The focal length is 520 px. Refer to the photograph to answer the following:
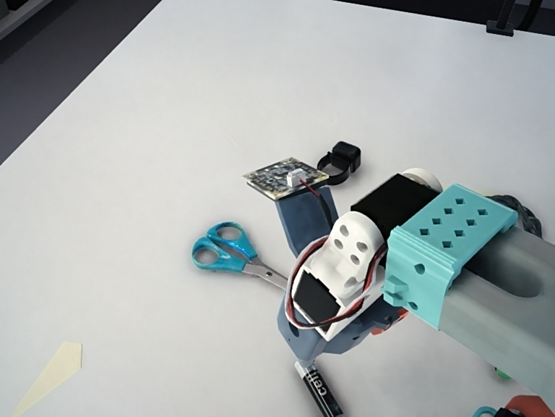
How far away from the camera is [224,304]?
0.444 m

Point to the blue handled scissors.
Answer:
[219,265]

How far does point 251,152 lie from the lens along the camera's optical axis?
0.579 metres

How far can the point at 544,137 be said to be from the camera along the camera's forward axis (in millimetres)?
615

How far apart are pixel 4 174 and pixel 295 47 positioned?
0.415m

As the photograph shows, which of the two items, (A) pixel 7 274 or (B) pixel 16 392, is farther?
(A) pixel 7 274

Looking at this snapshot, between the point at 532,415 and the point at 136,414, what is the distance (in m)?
0.265

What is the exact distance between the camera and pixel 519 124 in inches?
24.88

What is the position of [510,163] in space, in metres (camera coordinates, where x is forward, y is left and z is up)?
(0.581, -0.262, 0.050)

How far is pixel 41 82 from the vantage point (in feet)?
6.385

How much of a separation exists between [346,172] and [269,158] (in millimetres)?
91

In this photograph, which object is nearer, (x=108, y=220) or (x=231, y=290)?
(x=231, y=290)

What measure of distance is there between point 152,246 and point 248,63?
12.99 inches

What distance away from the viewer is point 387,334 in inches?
16.90

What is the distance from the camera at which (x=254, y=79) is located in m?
0.677

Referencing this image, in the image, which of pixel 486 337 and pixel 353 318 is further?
pixel 353 318

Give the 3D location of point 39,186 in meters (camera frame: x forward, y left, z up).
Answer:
(0.532, 0.245, 0.023)

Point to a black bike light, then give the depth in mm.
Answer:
(343, 153), 539 mm

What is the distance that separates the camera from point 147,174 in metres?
0.549
